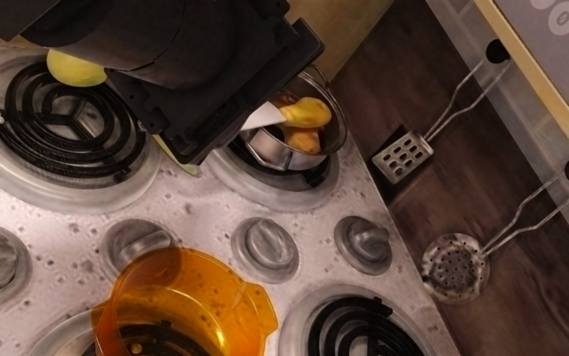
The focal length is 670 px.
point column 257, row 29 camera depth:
0.336 meters
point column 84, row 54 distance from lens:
0.264 meters
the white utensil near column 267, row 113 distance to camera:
0.496 meters
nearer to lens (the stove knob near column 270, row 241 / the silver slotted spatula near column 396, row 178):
The stove knob
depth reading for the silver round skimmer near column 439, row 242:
0.514 meters
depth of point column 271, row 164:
0.473 meters
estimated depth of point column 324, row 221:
0.533 meters
